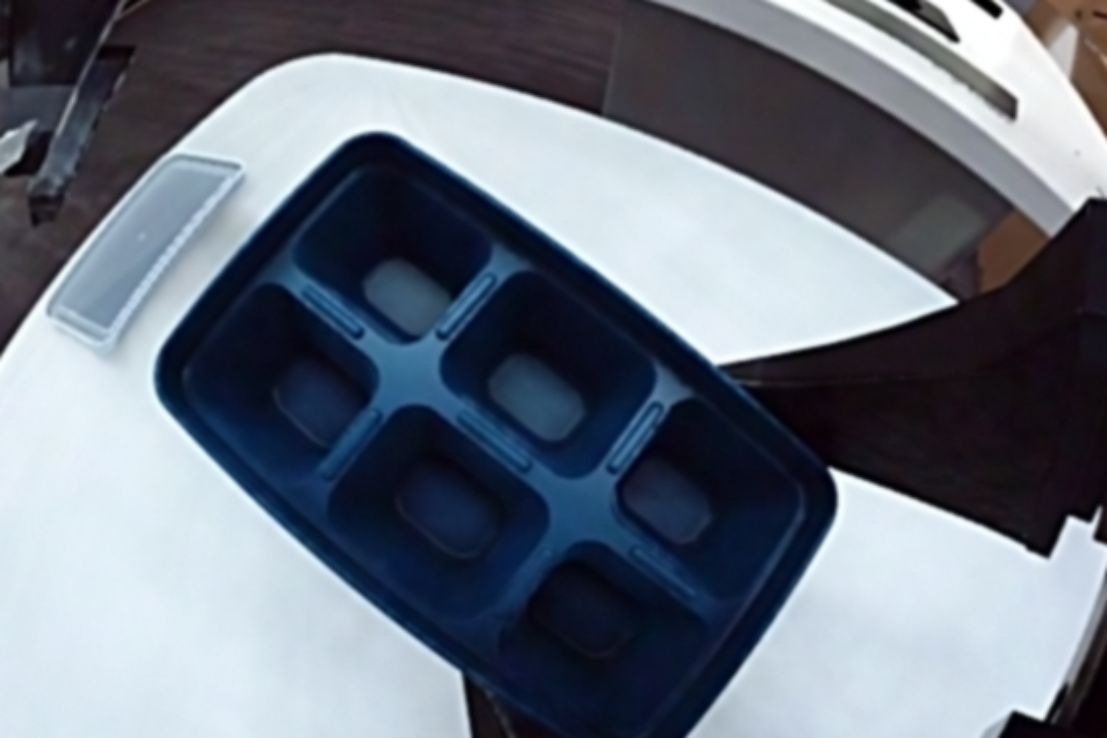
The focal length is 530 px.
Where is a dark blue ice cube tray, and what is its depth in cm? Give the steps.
Pixel: (392, 416)
Edges: (372, 604), (623, 290)
Apparent span = √((623 - 372)² + (604 - 290)²) = 402 px
Physical span ≈ 6.3 cm
Depth = focal length × physical span / apparent span = 530 × 6.3 / 402 = 8.3 cm
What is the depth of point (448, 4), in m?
1.467
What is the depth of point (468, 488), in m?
0.109
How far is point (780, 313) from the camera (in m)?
0.210
